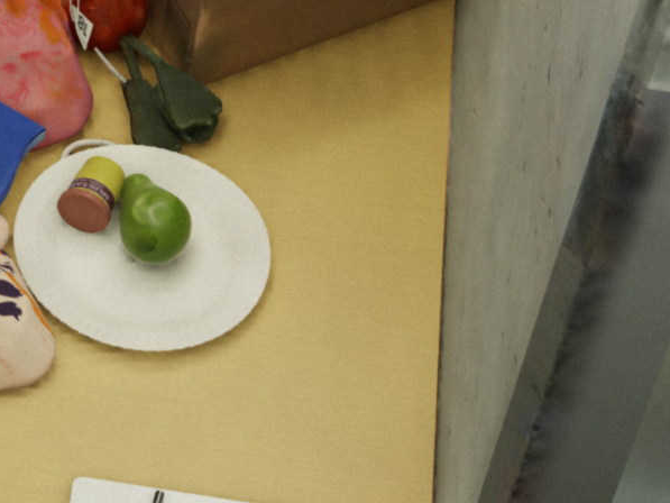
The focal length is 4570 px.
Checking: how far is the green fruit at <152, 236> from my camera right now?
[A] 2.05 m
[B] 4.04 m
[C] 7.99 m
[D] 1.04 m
[B]
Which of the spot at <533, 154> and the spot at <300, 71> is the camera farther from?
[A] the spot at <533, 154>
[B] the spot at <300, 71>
[B]
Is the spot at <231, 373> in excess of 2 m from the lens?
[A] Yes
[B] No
[A]
